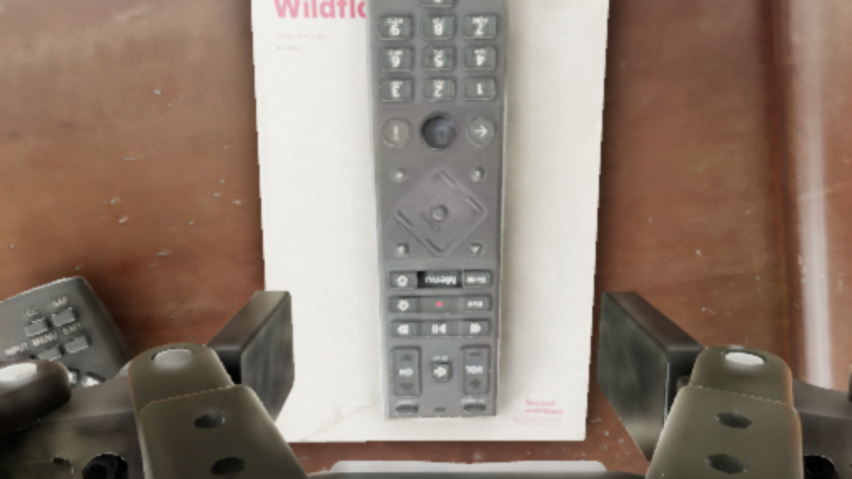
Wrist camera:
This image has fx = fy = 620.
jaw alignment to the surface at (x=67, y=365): 13.4 centimeters to the left; 4.1 centimeters down
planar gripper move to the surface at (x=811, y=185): 13.3 centimeters to the right; 2.3 centimeters up
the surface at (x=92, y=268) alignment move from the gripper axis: 13.4 centimeters to the left; 1.1 centimeters down
